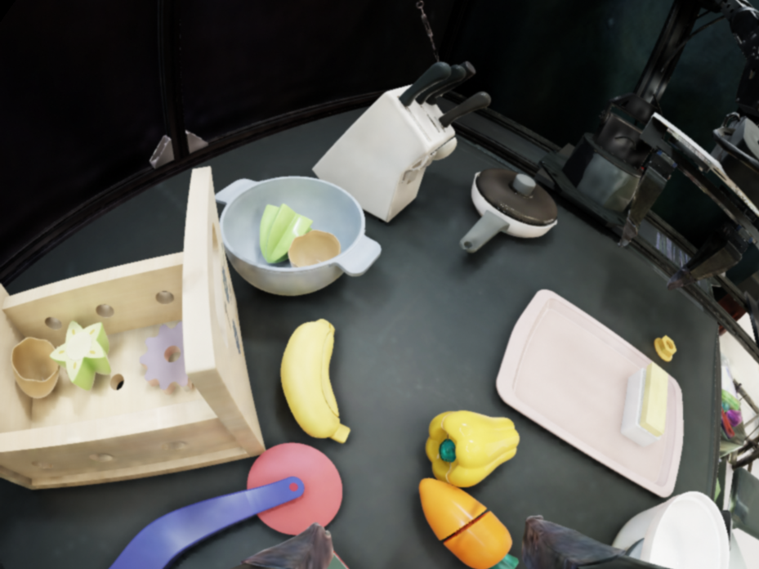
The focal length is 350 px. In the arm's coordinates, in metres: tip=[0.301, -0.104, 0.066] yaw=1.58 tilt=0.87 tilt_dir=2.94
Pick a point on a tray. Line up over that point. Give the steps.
Tray: at (542, 371)
Spot straight below the gripper: (369, 534)
Offset right in the image ≈ 0.144 m
Offset up in the image ≈ 0.134 m
Image right, in the arm's axes = (cos(yaw), sin(yaw)) = (cos(1.58), sin(1.58)) = (-0.009, 1.000)
Image up, in the arm's axes = (-sin(yaw), cos(yaw)) = (-1.000, -0.009)
Move = offset right × image right + offset up × image up = 0.144 × (-0.009, 1.000) + 0.134 × (-1.000, -0.009) = (-0.135, 0.143) m
Target = tip + move = (0.301, -0.104) + (-0.135, 0.143) = (0.166, 0.039) m
Distance to move = √((-0.135)² + 0.143²) = 0.197 m
Lined up before the move (within 0.02 m)? 0.197 ≥ 0.02, so no
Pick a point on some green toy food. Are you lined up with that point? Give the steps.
Green toy food: at (286, 228)
Spot straight below the gripper: (369, 534)
Offset right in the image ≈ -0.094 m
Offset up in the image ≈ 0.217 m
Image right, in the arm's axes = (cos(yaw), sin(yaw)) = (cos(1.58), sin(1.58)) = (-0.009, 1.000)
Image up, in the arm's axes = (-sin(yaw), cos(yaw)) = (-1.000, -0.009)
Move = offset right × image right + offset up × image up = -0.094 × (-0.009, 1.000) + 0.217 × (-1.000, -0.009) = (-0.216, -0.096) m
Target = tip + move = (0.301, -0.104) + (-0.216, -0.096) = (0.085, -0.200) m
Distance to move = √((-0.216)² + (-0.096)²) = 0.236 m
Lined up (within 0.02 m)? 0.236 ≥ 0.02, so no
